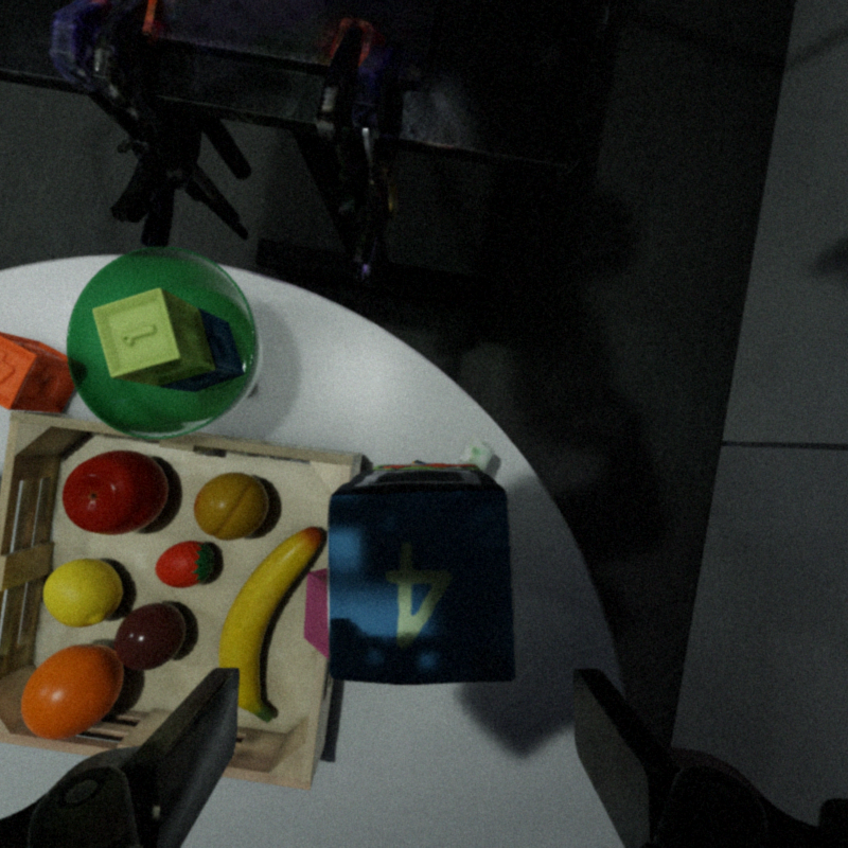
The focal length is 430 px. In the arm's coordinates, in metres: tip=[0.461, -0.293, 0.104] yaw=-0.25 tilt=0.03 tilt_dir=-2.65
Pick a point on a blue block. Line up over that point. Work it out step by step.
Blue block: pixel (387, 620)
Spot straight below the gripper: (414, 605)
Gap right in the image: about -0.011 m
Gap up in the image: about -0.006 m
Image right, in the arm's axes = (cos(yaw), sin(yaw)) = (cos(-0.25), sin(-0.25)) = (0.969, -0.247)
Image up, in the arm's axes = (-sin(yaw), cos(yaw)) = (0.247, 0.969)
Move = gap right * image right + gap up * image up = -0.011 * (0.969, -0.247) + (-0.006) * (0.247, 0.969) = (-0.012, -0.003) m
Goal = tip + move = (0.461, -0.293) + (-0.012, -0.003) = (0.449, -0.296) m
Length of the move = sqrt((-0.012)^2 + (-0.003)^2) = 0.012 m
Lined up already (within 0.02 m)? 0.012 < 0.02, so yes
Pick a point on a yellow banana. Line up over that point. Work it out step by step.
Yellow banana: pixel (263, 580)
Spot straight below the gripper: (414, 605)
Gap right in the image: about -0.139 m
Gap up in the image: about -0.059 m (as if seen from straight overhead; perspective puts the point's pixel above the landing spot)
Image right, in the arm's axes = (cos(yaw), sin(yaw)) = (cos(-0.25), sin(-0.25)) = (0.969, -0.247)
Image up, in the arm's axes = (-sin(yaw), cos(yaw)) = (0.247, 0.969)
Move = gap right * image right + gap up * image up = -0.139 * (0.969, -0.247) + (-0.059) * (0.247, 0.969) = (-0.149, -0.023) m
Goal = tip + move = (0.461, -0.293) + (-0.149, -0.023) = (0.312, -0.316) m
Length of the move = sqrt((-0.149)^2 + (-0.023)^2) = 0.151 m
Lined up already (within 0.02 m)? 0.151 >= 0.02, so no
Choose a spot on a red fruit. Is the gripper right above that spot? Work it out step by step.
Red fruit: pixel (108, 502)
Spot straight below the gripper: (414, 605)
Gap right in the image: about -0.257 m
Gap up in the image: about 0.012 m
Image right, in the arm's axes = (cos(yaw), sin(yaw)) = (cos(-0.25), sin(-0.25)) = (0.969, -0.247)
Image up, in the arm's axes = (-sin(yaw), cos(yaw)) = (0.247, 0.969)
Move = gap right * image right + gap up * image up = -0.257 * (0.969, -0.247) + 0.012 * (0.247, 0.969) = (-0.246, 0.075) m
Goal = tip + move = (0.461, -0.293) + (-0.246, 0.075) = (0.215, -0.218) m
Length of the move = sqrt((-0.246)^2 + 0.075^2) = 0.257 m
Lined up (within 0.02 m)? 0.257 >= 0.02, so no
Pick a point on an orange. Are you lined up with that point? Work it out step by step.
Orange: pixel (55, 709)
Spot straight below the gripper: (414, 605)
Gap right in the image: about -0.291 m
Gap up in the image: about -0.152 m
Image right, in the arm's axes = (cos(yaw), sin(yaw)) = (cos(-0.25), sin(-0.25)) = (0.969, -0.247)
Image up, in the arm's axes = (-sin(yaw), cos(yaw)) = (0.247, 0.969)
Move = gap right * image right + gap up * image up = -0.291 * (0.969, -0.247) + (-0.152) * (0.247, 0.969) = (-0.320, -0.075) m
Goal = tip + move = (0.461, -0.293) + (-0.320, -0.075) = (0.141, -0.368) m
Length of the move = sqrt((-0.320)^2 + (-0.075)^2) = 0.329 m
Lined up (within 0.02 m)? 0.329 >= 0.02, so no
